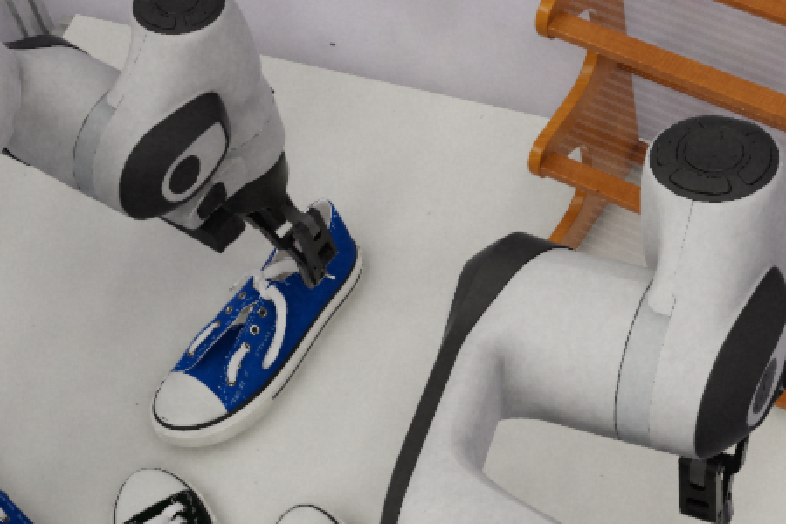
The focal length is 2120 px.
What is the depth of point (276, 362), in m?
1.855
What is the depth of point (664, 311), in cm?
111.2
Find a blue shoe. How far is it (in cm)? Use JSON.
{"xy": [273, 339], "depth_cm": 184.6}
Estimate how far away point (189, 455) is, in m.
1.856
